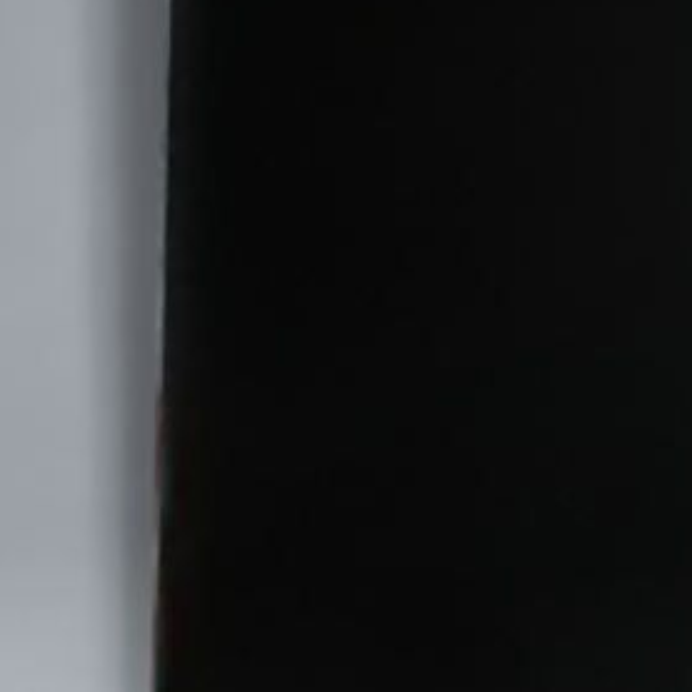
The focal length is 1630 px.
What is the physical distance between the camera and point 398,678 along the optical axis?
0.576ft

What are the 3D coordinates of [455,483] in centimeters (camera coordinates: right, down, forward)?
(1.2, 1.5, 18.1)

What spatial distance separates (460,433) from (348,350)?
16 mm

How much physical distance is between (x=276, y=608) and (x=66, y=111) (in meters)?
0.067

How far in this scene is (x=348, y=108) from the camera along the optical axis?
193 mm

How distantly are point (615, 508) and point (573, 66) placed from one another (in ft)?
0.176

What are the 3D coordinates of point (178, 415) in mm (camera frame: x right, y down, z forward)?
(-18, 8, 183)

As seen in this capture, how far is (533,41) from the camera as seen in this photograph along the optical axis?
0.195m

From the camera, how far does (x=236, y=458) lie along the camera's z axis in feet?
0.597

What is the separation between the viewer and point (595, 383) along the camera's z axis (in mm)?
184

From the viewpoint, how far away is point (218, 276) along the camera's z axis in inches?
7.37

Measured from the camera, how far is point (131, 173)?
0.200 metres

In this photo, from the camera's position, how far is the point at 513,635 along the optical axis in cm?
17.7

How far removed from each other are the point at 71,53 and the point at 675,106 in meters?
0.074
